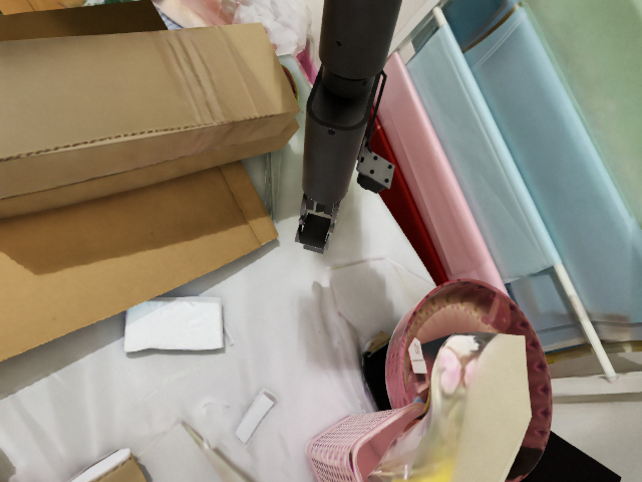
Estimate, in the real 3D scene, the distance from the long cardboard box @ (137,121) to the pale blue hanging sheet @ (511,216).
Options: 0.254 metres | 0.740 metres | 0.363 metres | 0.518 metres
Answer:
0.740 metres
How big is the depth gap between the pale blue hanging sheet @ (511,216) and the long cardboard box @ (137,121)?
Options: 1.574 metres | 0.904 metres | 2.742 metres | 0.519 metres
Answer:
0.519 metres
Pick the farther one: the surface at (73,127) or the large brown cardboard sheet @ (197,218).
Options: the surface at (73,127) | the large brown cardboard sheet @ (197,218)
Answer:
the large brown cardboard sheet @ (197,218)
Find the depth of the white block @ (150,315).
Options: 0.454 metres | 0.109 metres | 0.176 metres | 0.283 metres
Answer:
0.454 metres
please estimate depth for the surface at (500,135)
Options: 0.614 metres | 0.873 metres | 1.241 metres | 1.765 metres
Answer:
0.873 metres
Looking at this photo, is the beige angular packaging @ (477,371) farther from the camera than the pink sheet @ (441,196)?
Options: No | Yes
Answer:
No
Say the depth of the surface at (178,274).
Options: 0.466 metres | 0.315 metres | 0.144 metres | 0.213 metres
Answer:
0.466 metres
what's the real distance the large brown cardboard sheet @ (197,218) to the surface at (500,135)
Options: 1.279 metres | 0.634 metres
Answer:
0.634 metres
